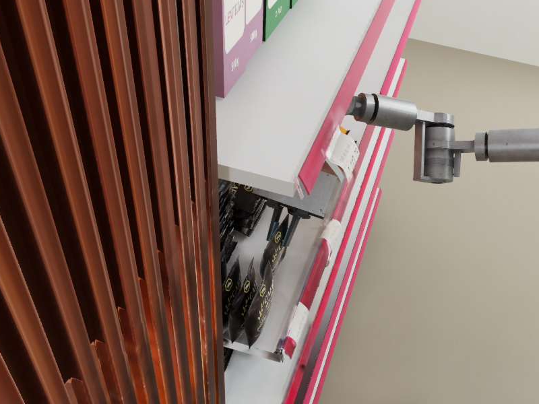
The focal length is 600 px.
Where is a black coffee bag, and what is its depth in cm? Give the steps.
Position in the image: (238, 322)
Edge pixels: (230, 339), (253, 267)
Size in the image = √((253 − 230)² + (339 − 267)²) = 76 px
Real size ≈ 13.5 cm
Depth = focal length × real size / size in the image = 600 × 13.5 / 76 = 106.6 cm
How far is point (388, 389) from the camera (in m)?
2.475
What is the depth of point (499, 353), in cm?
266.2
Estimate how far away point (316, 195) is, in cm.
114.7
